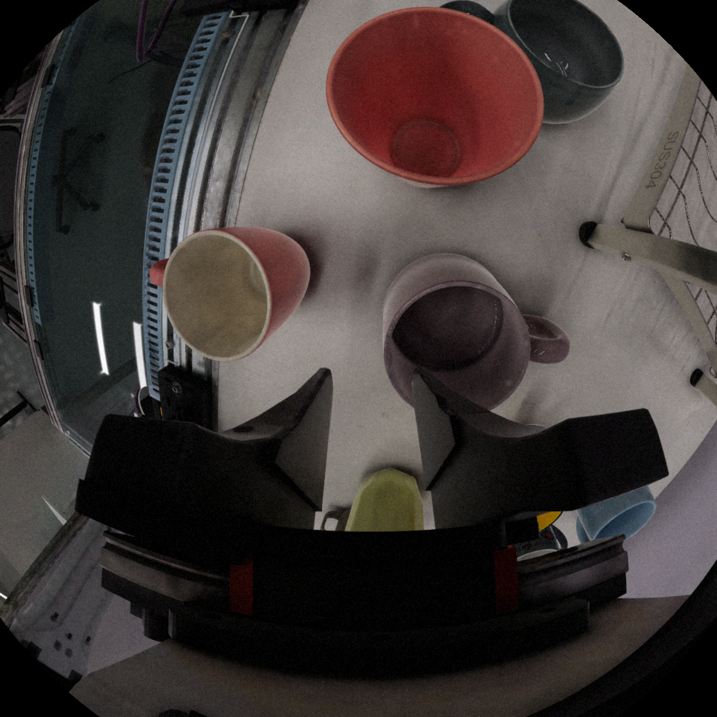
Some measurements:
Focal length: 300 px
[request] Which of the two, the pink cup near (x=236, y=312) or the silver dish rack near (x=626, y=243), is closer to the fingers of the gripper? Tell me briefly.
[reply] closer: the pink cup
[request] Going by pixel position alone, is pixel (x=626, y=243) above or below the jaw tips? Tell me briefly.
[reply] In the camera image, pixel (x=626, y=243) is above the jaw tips.
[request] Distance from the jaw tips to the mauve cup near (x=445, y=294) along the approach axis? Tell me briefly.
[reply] Around 10cm to go.
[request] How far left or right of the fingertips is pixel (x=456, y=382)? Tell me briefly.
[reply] Probably 7cm to the right.
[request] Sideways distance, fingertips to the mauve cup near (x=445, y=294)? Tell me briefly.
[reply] 6cm to the right.
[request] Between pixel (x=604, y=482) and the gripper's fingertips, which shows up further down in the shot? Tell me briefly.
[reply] Pixel (x=604, y=482) is further down in the shot.
